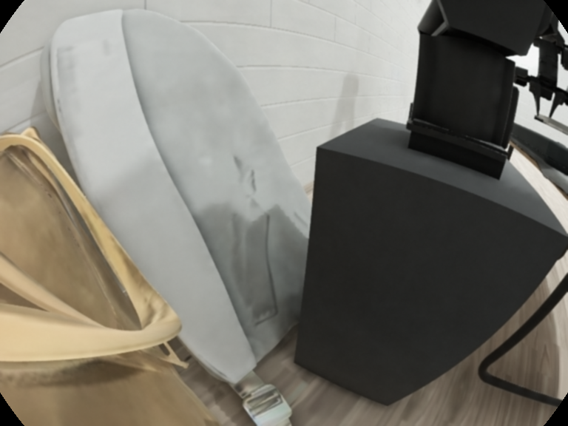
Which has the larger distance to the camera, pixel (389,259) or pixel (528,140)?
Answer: pixel (528,140)
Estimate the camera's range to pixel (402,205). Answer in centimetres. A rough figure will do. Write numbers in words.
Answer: ten centimetres
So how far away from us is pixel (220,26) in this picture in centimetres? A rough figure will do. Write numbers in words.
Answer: twenty-seven centimetres
